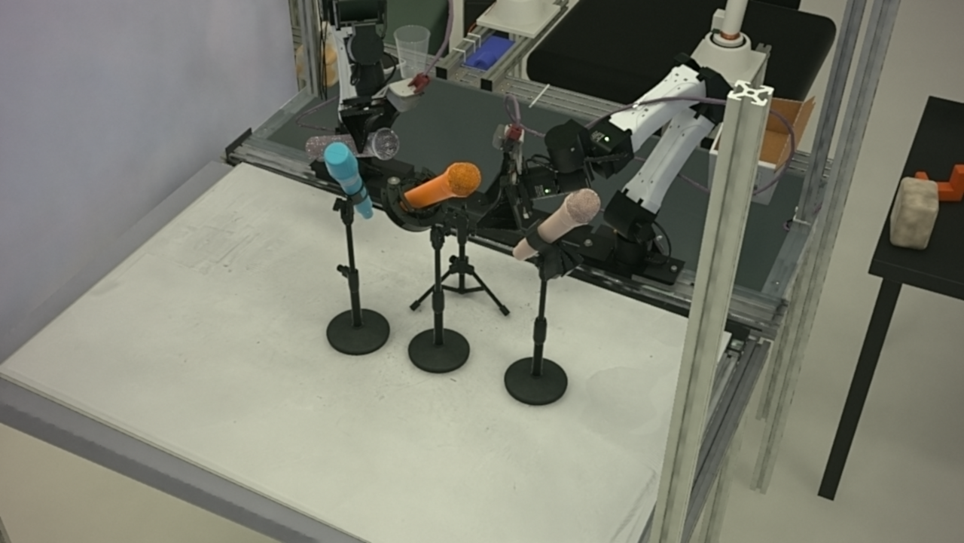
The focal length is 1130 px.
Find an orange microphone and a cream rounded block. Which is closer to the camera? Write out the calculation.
Orange microphone: pixel (462, 186), depth ≈ 167.2 cm
Cream rounded block: pixel (921, 194), depth ≈ 221.2 cm
Depths: 167.2 < 221.2
Closer: orange microphone
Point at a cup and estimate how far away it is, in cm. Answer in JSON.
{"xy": [414, 65], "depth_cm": 267.2}
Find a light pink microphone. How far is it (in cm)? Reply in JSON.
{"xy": [575, 213], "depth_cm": 162.1}
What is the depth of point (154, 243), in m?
2.218
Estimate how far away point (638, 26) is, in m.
3.301
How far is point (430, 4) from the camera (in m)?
3.886
